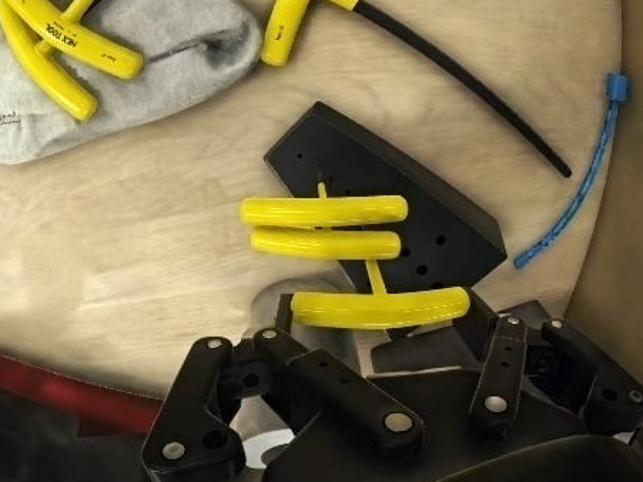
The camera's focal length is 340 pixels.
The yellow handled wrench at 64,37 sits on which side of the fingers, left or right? Left, no doubt.
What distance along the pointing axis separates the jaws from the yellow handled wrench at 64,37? Still 3.2cm.
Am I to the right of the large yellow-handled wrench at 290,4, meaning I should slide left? yes
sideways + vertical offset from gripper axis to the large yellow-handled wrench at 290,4 You'd move 4.3cm to the left and 17.0cm up.
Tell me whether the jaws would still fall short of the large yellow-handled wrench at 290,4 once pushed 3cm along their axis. yes
